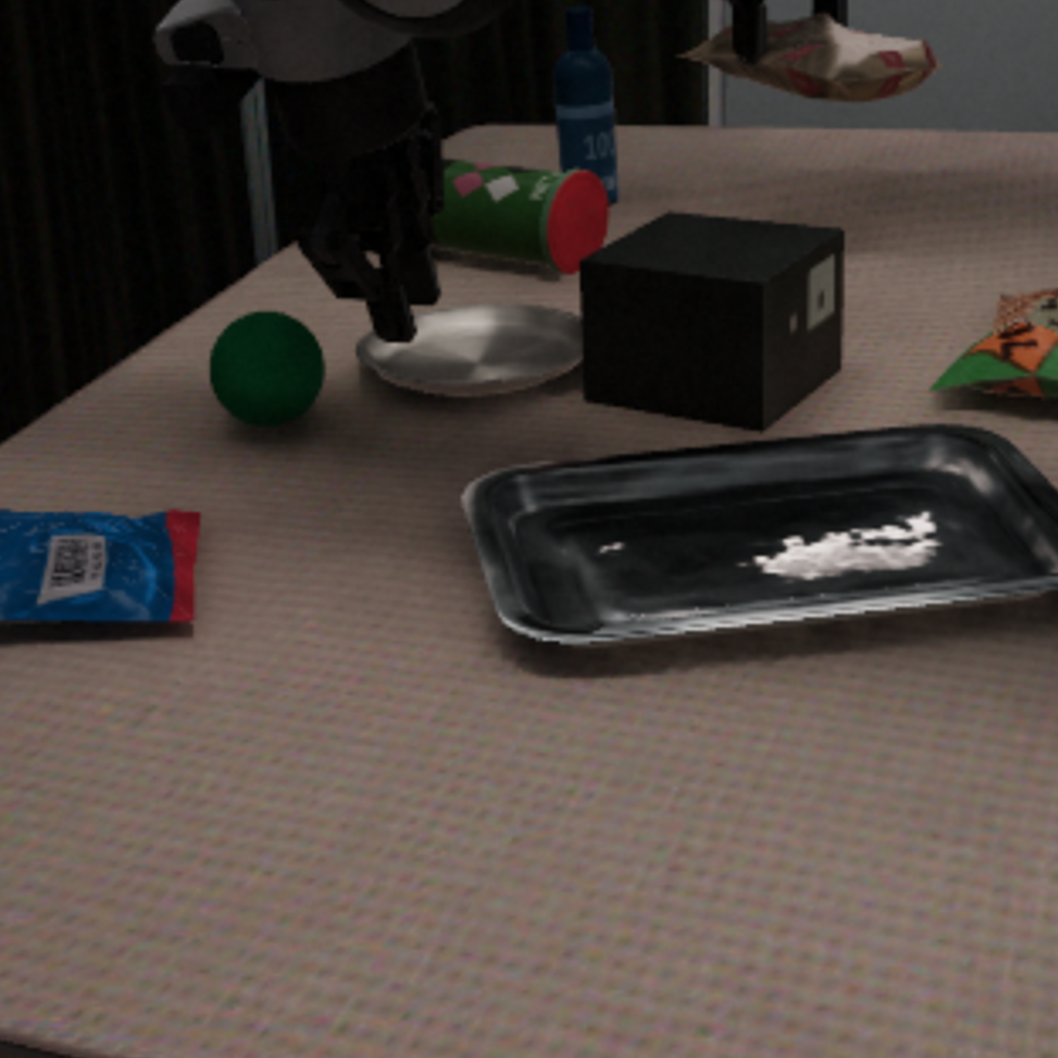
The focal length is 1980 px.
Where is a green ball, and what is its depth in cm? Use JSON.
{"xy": [259, 391], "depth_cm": 106.4}
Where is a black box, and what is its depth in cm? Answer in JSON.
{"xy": [781, 300], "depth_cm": 102.3}
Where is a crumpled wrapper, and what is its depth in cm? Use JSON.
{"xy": [846, 69], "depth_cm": 122.6}
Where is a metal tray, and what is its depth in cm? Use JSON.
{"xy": [629, 537], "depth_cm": 91.8}
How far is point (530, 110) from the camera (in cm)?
175.5
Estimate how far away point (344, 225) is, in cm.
100.4
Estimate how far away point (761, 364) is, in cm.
101.8
